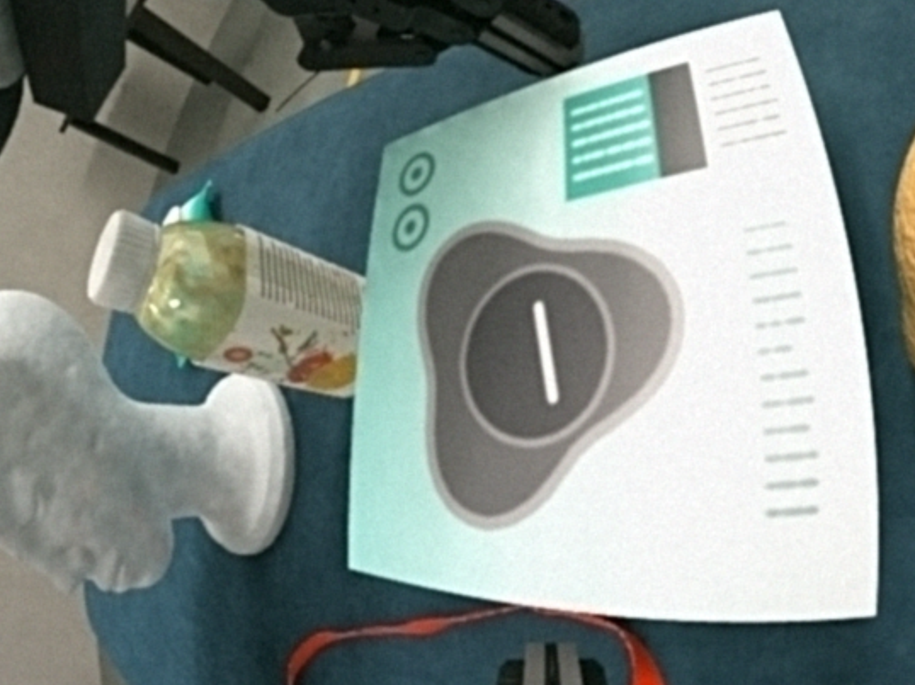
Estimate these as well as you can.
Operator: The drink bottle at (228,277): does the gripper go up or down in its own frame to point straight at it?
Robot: up
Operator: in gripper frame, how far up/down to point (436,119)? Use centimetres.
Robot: 25.2 cm up
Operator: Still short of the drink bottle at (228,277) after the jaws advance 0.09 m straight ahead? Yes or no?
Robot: no
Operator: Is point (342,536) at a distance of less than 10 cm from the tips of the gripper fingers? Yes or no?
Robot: no
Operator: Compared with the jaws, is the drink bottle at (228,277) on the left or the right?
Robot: left
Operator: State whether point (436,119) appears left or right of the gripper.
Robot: left
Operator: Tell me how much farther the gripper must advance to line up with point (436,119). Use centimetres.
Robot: 20.8 cm
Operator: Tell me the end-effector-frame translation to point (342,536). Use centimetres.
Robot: 12.4 cm left; 2.2 cm down; 17.6 cm forward
